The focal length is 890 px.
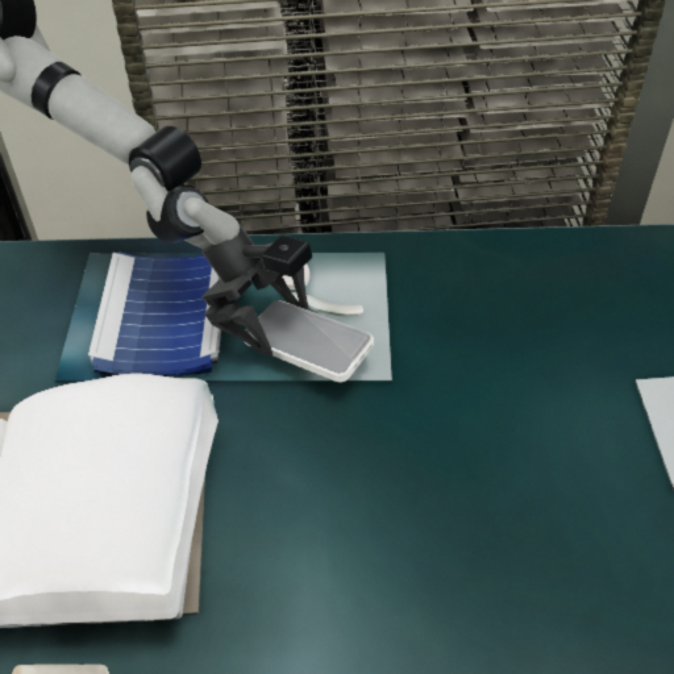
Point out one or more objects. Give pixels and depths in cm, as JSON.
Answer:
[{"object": "dark phone", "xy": [315, 340], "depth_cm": 107.3}, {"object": "curved white bar", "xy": [341, 312], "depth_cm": 115.9}]

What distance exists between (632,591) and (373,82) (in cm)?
69.9

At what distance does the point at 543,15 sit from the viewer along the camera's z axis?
3.629 feet

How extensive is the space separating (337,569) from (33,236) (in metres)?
1.088

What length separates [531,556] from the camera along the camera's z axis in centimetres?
93.7

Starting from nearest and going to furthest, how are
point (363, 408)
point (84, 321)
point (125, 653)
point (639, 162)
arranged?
point (125, 653)
point (363, 408)
point (84, 321)
point (639, 162)

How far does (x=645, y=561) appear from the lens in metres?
0.931

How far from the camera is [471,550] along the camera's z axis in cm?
94.1

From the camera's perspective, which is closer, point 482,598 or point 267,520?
point 482,598

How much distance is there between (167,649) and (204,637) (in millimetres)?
37

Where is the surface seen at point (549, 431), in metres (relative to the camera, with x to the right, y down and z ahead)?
(0.248, 0.110, 1.043)

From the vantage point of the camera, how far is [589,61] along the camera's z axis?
3.956 feet

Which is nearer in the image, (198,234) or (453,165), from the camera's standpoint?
(198,234)

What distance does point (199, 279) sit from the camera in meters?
1.194

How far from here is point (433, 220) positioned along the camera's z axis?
1344mm

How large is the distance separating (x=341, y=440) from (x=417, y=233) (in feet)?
1.228

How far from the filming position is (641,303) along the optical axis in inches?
46.41

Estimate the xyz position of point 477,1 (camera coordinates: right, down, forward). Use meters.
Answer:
(0.183, -0.437, 1.165)
